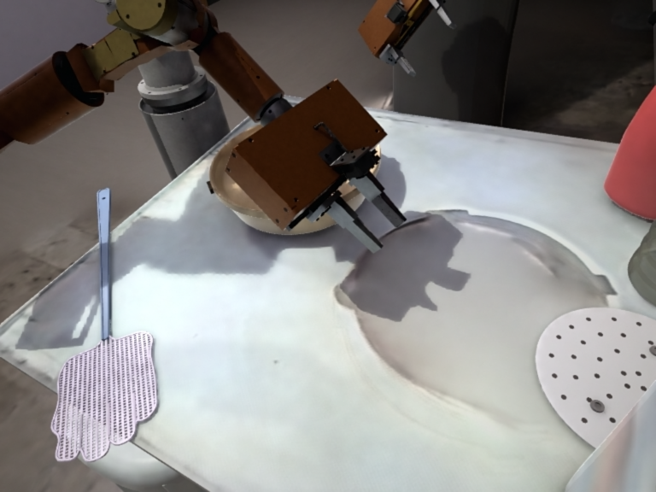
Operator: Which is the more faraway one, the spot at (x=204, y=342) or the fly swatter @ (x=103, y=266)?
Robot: The more distant is the fly swatter @ (x=103, y=266).
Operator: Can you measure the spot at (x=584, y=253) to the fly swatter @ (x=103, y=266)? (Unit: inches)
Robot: About 25.3 inches.
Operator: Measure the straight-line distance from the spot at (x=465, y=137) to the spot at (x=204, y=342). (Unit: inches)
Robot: roughly 21.4 inches
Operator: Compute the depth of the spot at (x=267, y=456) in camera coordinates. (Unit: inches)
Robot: That's 15.2 inches.
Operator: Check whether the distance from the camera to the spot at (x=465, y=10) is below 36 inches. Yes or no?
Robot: No
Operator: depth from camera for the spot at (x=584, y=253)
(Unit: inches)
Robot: I'd say 20.2 inches.
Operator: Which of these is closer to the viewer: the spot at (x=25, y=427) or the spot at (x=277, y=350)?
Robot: That would be the spot at (x=277, y=350).
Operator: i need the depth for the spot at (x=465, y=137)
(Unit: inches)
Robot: The camera is 28.4 inches from the spot at (x=465, y=137).
